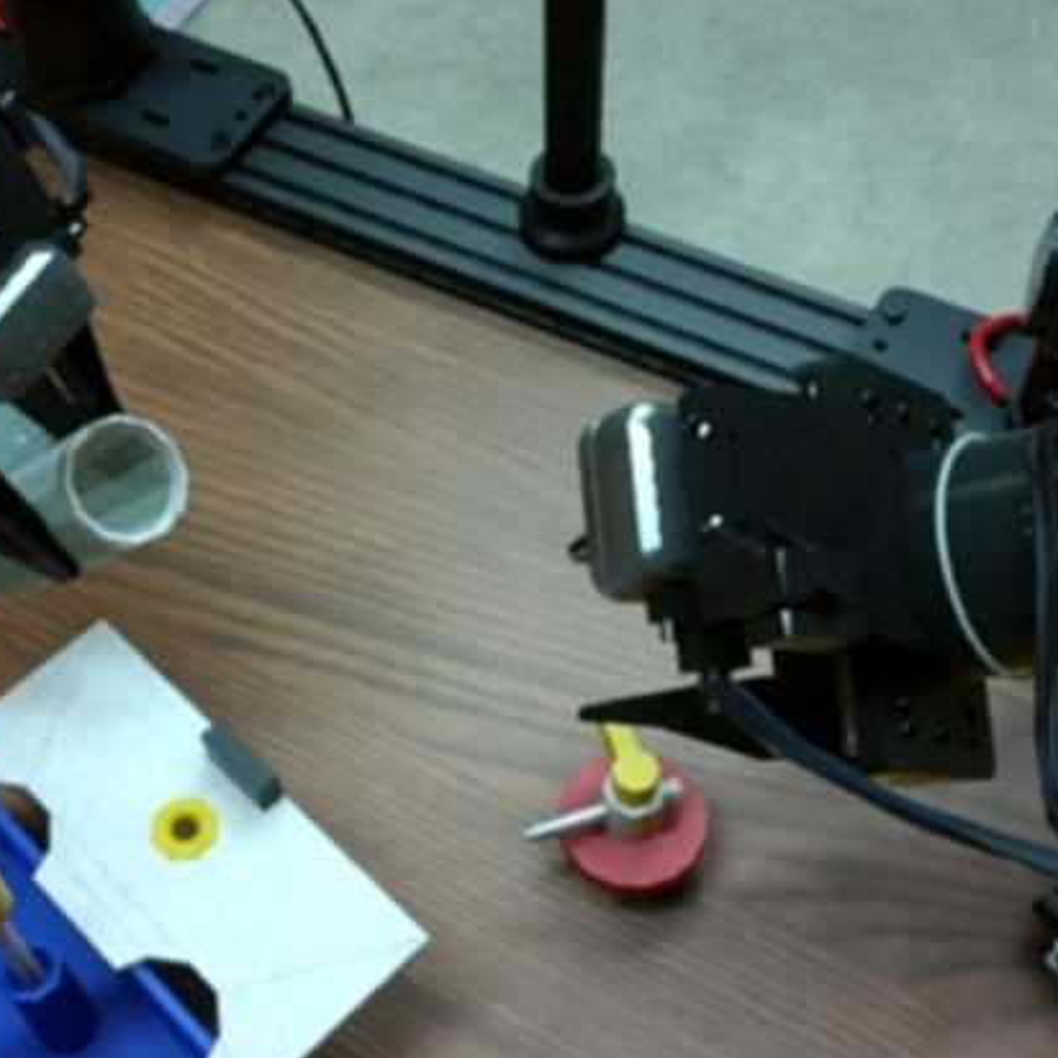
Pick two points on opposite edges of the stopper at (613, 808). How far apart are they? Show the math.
Real size ≈ 5.4 cm
Opposite edges: (570, 778), (695, 866)
Apparent size = sqrt((695 - 570)^2 + (866 - 778)^2) = 153 px
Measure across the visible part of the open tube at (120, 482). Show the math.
Real size ≈ 4.5 cm
Opposite edges: (49, 528), (176, 447)
Apparent size = sqrt((176 - 49)^2 + (528 - 447)^2) = 151 px
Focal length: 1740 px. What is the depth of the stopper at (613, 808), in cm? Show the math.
Distance = focal length * real size / apparent size = 1740 * 5.4 / 153 = 61.4 cm
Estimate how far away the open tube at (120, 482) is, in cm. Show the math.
Distance = focal length * real size / apparent size = 1740 * 4.5 / 151 = 51.9 cm
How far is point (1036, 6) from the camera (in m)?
1.977
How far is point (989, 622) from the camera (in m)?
0.396
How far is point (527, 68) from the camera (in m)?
1.964
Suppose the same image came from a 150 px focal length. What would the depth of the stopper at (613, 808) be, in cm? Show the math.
Distance = focal length * real size / apparent size = 150 * 5.4 / 153 = 5.3 cm
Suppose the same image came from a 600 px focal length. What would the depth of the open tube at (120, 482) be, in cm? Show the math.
Distance = focal length * real size / apparent size = 600 * 4.5 / 151 = 17.9 cm
